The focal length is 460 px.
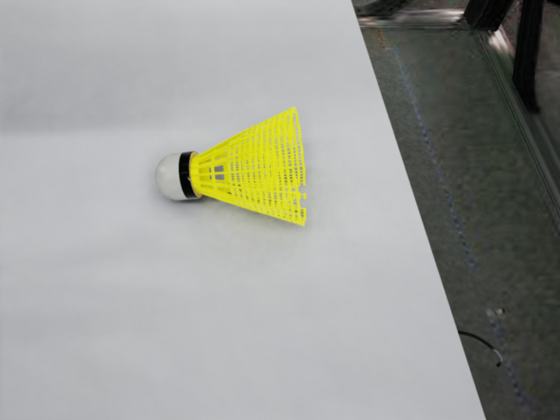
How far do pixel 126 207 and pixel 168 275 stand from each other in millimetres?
47

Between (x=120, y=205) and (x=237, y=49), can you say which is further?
(x=237, y=49)

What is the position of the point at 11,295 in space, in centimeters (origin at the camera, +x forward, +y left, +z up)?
(21.9, 12.7, -4.1)

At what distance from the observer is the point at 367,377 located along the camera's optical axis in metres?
0.21

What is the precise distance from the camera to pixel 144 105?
0.29m

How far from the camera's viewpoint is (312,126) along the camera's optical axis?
0.956 feet

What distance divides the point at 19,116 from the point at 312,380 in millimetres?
225

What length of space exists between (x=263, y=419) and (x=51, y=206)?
15.4 cm

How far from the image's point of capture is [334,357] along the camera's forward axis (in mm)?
217

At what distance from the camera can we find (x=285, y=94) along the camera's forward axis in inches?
11.96

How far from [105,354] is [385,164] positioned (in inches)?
7.26

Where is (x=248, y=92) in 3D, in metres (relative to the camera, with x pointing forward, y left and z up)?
(0.302, 0.021, 0.077)

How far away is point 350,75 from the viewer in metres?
0.32

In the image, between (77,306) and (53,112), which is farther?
(53,112)

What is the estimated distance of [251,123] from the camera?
288 millimetres

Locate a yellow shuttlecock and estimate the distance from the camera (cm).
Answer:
(193, 171), 23.5 cm

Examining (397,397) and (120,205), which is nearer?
(397,397)

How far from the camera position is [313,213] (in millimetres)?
257
